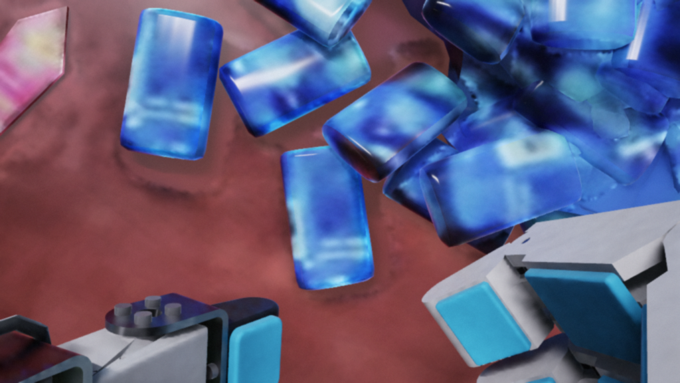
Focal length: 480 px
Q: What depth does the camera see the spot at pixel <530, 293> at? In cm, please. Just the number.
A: 13.4
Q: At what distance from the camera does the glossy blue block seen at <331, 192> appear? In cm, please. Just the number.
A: 21.3
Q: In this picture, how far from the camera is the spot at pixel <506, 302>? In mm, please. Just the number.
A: 132
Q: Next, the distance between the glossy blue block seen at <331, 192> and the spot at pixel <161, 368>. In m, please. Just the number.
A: 0.118
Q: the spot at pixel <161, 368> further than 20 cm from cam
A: No.
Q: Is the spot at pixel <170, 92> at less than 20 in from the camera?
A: Yes.
